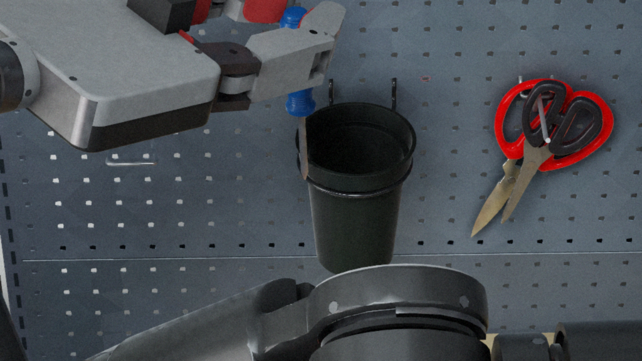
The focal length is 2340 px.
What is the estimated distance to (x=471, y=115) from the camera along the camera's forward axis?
1874 mm

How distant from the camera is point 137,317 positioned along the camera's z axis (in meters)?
2.016

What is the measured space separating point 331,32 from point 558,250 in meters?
0.447

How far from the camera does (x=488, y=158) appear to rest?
190.4 centimetres

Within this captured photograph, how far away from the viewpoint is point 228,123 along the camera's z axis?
6.154 feet

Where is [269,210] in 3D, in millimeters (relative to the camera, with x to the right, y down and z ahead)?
(-43, 25, 1938)

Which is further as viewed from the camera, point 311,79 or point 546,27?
point 546,27

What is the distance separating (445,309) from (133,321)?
0.879 m

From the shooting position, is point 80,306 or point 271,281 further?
point 80,306

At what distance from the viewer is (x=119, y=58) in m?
1.486

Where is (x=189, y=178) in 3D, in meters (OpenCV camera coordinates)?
(-0.107, -0.002, 1.913)

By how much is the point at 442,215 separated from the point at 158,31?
479mm

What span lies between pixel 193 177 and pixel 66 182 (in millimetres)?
104

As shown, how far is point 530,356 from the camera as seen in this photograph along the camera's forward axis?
1.162 metres

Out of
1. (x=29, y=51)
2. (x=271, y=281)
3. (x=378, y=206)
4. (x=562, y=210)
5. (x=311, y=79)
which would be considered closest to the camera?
(x=271, y=281)

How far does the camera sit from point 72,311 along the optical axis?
6.597ft

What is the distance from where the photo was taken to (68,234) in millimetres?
1952
